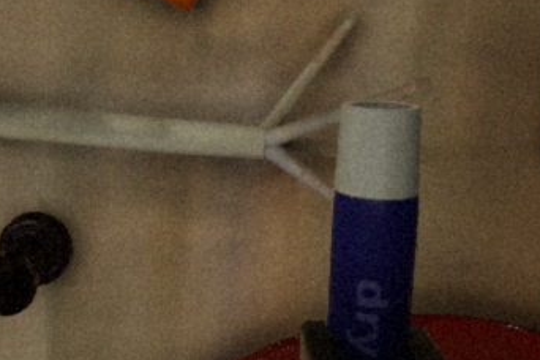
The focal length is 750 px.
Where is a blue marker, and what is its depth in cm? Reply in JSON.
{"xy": [368, 146], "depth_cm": 14.1}
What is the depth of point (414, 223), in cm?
14.6
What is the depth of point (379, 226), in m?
0.143
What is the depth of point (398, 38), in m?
0.277
